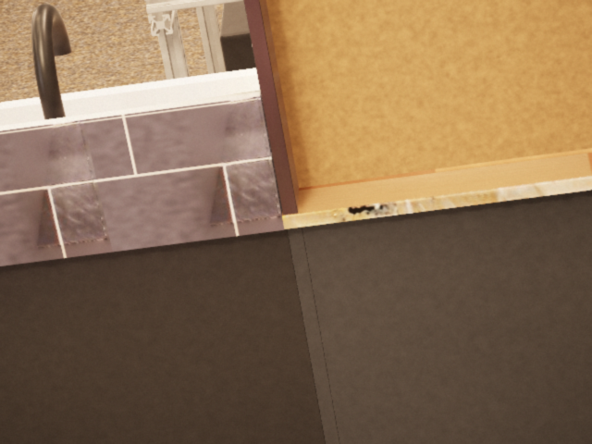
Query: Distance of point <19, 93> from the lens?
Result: 3.21 m
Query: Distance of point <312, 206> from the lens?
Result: 1.66 m
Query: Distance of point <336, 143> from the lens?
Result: 1.67 m
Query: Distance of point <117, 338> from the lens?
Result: 1.72 m
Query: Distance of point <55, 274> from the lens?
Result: 1.69 m
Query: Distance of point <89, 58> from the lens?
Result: 3.28 m
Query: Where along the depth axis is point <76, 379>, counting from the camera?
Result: 1.73 m
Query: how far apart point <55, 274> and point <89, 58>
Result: 1.62 m
